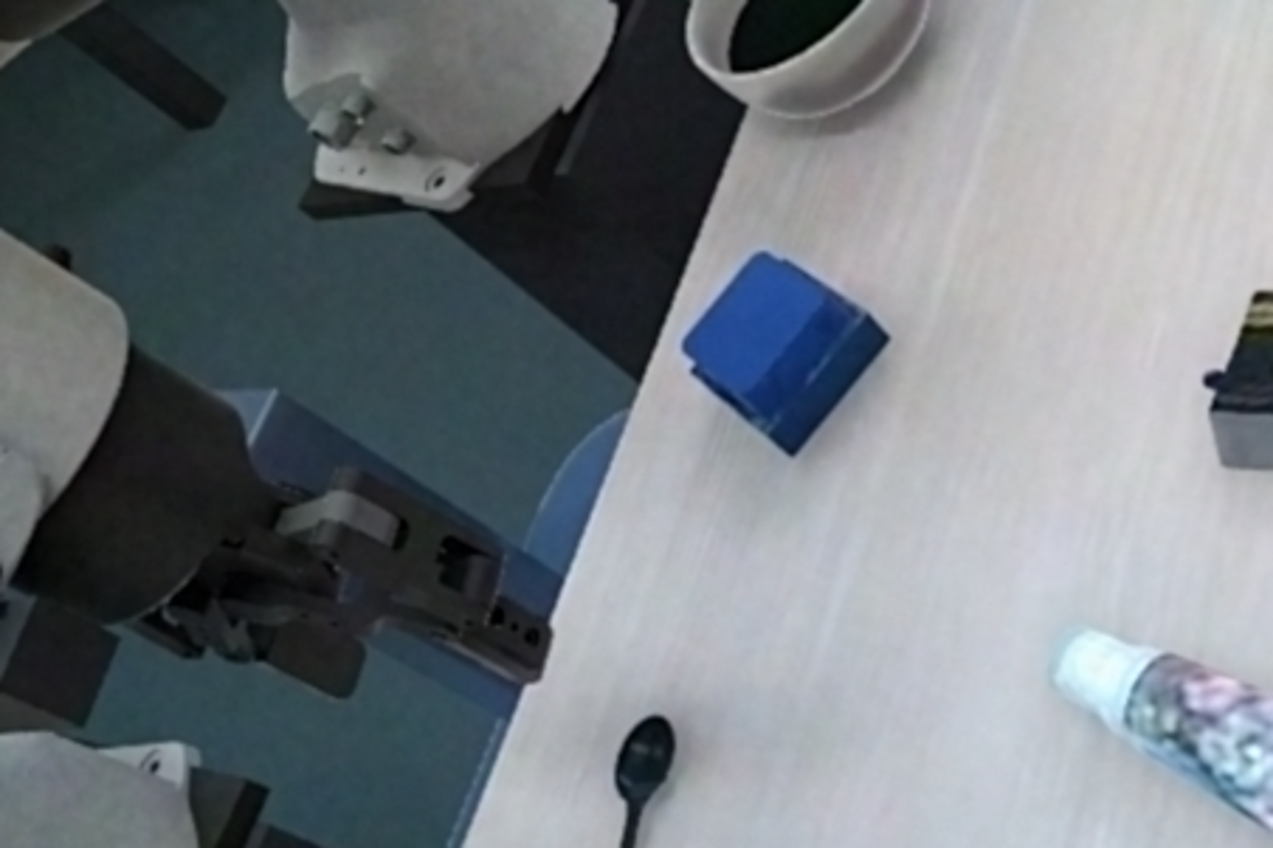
Please work out how wide the blue block is. Answer in centimeters. Reply in plain English.
It measures about 7.0 cm.
Estimate how far from the lens the black spoon is. Answer in centimeters. Reply in plain English.
Its depth is about 69.2 cm.
